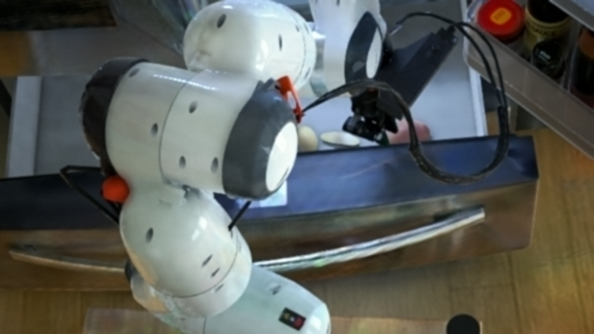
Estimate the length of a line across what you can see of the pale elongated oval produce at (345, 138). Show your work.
Physical size ≈ 6.5 cm
Opposite edges: (321, 135), (359, 140)
Size in pixels = √((359 - 321)² + (140 - 135)²) = 38 px
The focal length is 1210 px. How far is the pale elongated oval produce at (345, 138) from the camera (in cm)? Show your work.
Depth = focal length × physical size / size in pixels = 1210 × 6.5 / 38 = 207.0 cm
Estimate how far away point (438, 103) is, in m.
2.056
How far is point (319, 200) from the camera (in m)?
1.793
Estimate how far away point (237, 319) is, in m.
1.375
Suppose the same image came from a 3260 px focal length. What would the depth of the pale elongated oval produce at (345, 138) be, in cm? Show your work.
Depth = focal length × physical size / size in pixels = 3260 × 6.5 / 38 = 557.6 cm
